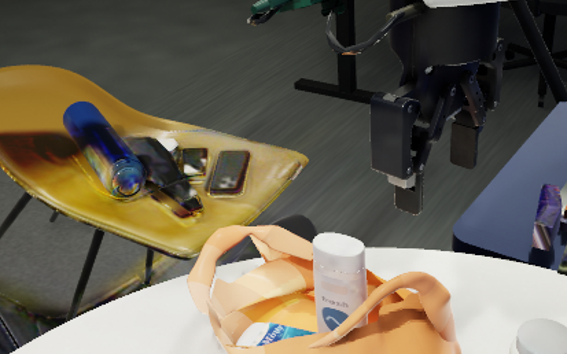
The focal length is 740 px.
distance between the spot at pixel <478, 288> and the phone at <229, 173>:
0.883 m
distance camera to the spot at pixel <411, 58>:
0.499 m
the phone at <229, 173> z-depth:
1.571 m
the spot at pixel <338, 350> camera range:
0.570 m
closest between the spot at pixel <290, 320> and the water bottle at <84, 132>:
The spot at pixel <290, 320>
